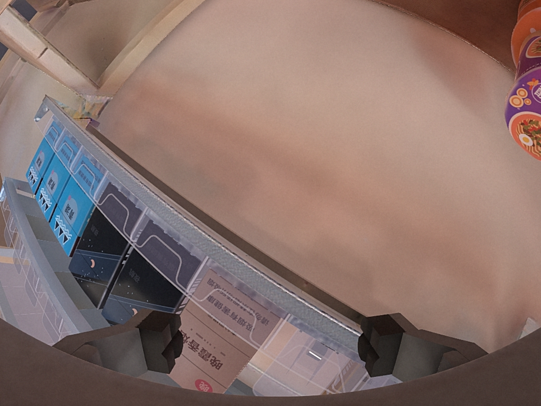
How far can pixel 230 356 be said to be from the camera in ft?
0.45

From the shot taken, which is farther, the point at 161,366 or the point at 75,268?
the point at 75,268

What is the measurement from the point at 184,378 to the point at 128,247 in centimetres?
10.5

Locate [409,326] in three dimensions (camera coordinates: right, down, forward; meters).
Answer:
(0.046, 0.041, 0.068)

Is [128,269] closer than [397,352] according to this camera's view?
No

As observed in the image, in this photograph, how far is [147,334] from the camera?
6.5 cm

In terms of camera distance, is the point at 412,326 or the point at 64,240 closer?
the point at 412,326

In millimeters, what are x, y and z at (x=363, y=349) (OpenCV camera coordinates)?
(34, 53, 76)

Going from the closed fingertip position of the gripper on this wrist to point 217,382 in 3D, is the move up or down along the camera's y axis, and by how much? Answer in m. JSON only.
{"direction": "down", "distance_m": 0.070}

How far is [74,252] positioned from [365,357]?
0.24m

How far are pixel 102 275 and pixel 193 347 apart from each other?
96mm

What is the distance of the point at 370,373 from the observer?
66mm

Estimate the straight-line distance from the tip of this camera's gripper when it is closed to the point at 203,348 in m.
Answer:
0.09

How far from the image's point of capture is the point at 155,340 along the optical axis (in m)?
0.07

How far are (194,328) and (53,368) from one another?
0.13 meters

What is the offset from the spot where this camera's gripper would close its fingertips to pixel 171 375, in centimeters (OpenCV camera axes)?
(-7.0, 7.3, 5.5)

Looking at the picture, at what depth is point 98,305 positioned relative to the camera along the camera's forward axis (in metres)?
0.16

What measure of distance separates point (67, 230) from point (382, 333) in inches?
10.14

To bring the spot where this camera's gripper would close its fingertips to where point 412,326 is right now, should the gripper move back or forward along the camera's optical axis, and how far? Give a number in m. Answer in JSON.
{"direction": "back", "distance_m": 0.017}

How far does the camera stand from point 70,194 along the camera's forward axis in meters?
0.19

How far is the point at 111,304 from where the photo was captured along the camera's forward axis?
0.524 ft

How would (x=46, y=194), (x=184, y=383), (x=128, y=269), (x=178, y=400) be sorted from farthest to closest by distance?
(x=46, y=194)
(x=128, y=269)
(x=184, y=383)
(x=178, y=400)

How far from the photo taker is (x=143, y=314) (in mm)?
75

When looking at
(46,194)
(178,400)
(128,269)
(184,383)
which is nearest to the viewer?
(178,400)

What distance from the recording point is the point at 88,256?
0.17m

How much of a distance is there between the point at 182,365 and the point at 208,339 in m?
0.03

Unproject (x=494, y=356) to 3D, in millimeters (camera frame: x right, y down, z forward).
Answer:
(49, 34, 32)
